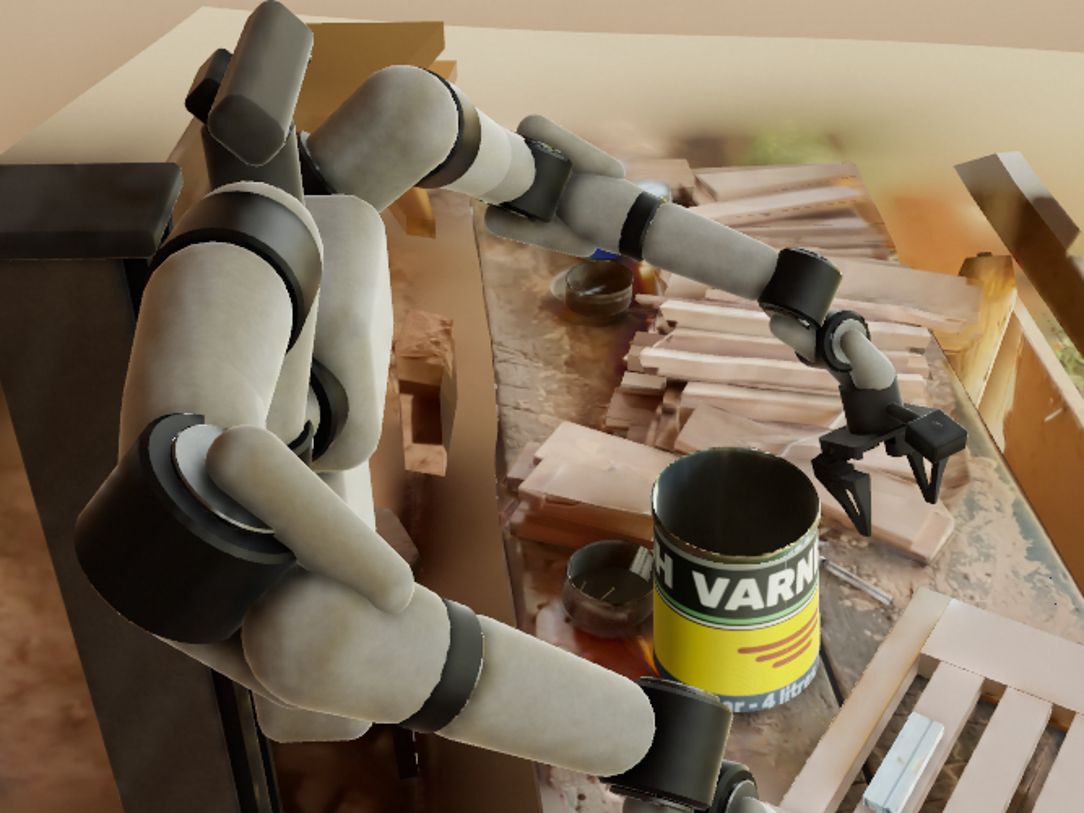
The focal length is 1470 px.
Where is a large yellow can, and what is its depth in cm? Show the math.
Location: (704, 560)
Edge pixels: (653, 579), (819, 579)
Span in the image = 819 - 653 = 166 px
Physical span ~ 15.3 cm
Distance = focal length * physical span / span in the image = 1470 * 15.3 / 166 = 135.5 cm
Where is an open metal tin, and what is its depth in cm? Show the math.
Location: (607, 298)
Edge pixels: (565, 288), (631, 288)
Span in the image = 631 - 565 = 66 px
Physical span ~ 8.7 cm
Distance = focal length * physical span / span in the image = 1470 * 8.7 / 66 = 193.8 cm
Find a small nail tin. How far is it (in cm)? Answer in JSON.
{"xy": [615, 569], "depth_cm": 154.9}
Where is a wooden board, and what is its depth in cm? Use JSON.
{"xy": [610, 511], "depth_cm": 153.3}
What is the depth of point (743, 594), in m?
1.307
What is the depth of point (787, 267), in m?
1.333
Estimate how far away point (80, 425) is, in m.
1.027
